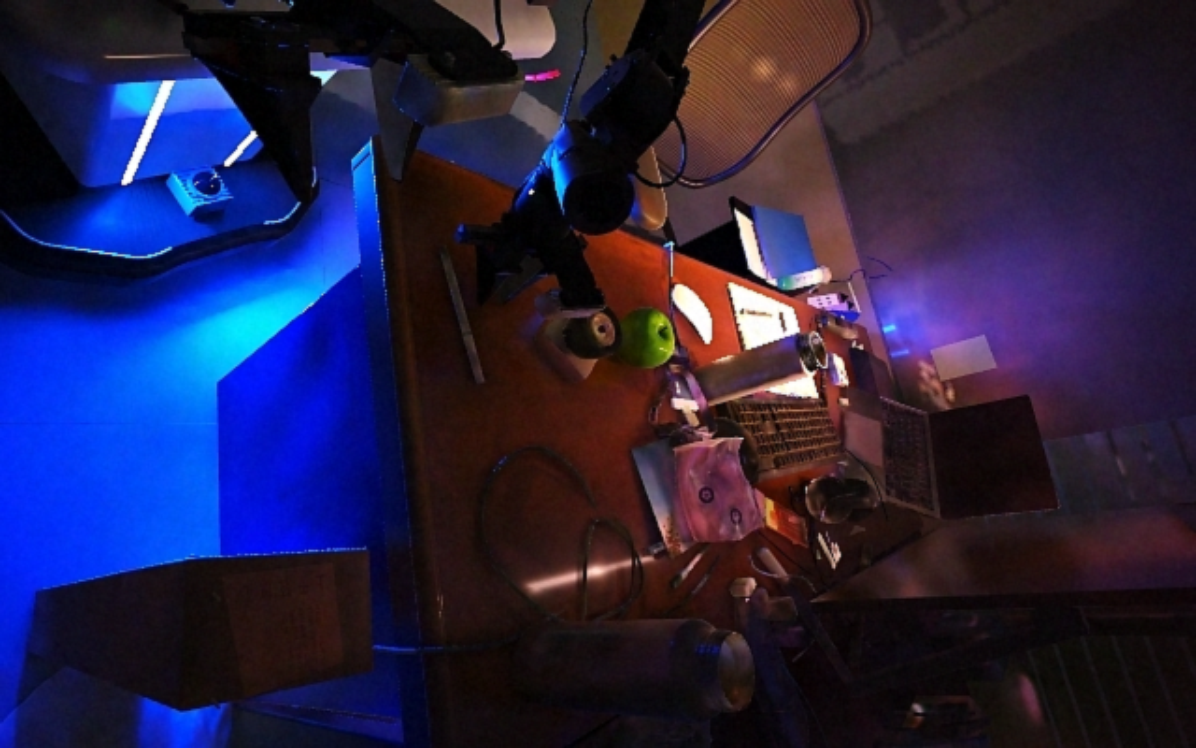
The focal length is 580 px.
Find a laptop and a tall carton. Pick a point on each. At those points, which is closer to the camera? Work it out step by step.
Laptop: at (942, 483), depth ≈ 130.0 cm
Tall carton: at (135, 627), depth ≈ 42.0 cm
Compare the depths: 42.0 < 130.0
Answer: tall carton
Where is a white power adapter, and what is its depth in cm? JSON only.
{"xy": [572, 369], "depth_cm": 67.8}
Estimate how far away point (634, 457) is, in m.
0.750
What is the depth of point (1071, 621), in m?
0.817
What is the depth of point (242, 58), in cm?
27.1
